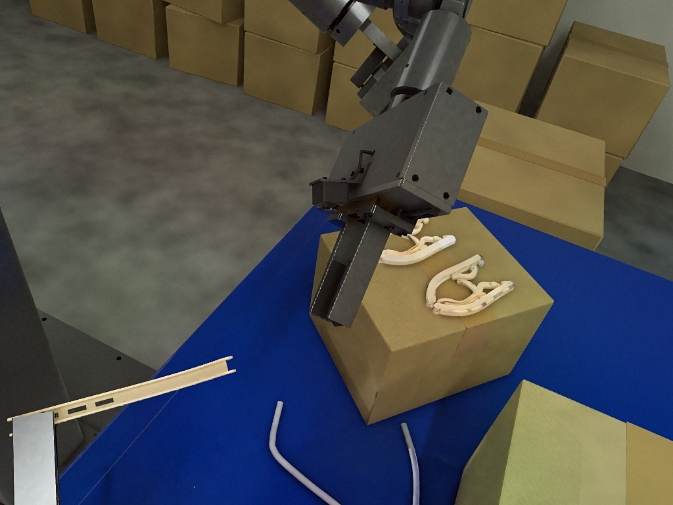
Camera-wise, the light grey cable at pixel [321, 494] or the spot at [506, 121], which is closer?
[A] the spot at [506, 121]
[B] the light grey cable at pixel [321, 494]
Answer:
B
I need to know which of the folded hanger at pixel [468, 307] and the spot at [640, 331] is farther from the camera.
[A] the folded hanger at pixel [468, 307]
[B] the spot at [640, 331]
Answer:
B
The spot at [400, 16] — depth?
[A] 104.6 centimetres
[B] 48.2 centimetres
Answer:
B
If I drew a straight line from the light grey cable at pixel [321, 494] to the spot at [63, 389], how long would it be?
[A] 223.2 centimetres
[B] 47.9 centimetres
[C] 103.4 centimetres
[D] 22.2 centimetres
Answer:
B
